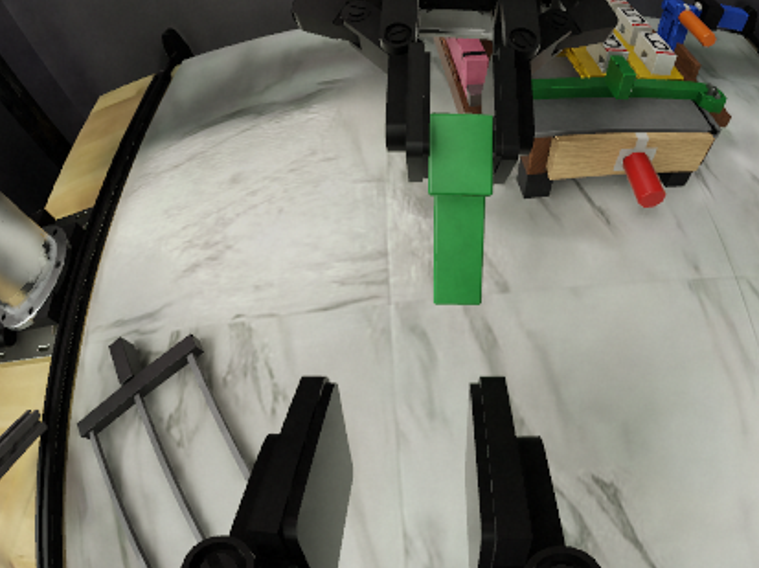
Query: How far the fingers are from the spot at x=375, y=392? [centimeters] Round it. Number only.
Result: 22
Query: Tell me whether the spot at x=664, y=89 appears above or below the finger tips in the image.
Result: above
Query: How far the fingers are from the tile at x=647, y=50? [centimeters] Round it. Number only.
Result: 38
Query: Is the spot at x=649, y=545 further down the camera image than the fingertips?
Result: yes
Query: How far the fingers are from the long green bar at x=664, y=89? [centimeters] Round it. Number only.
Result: 36
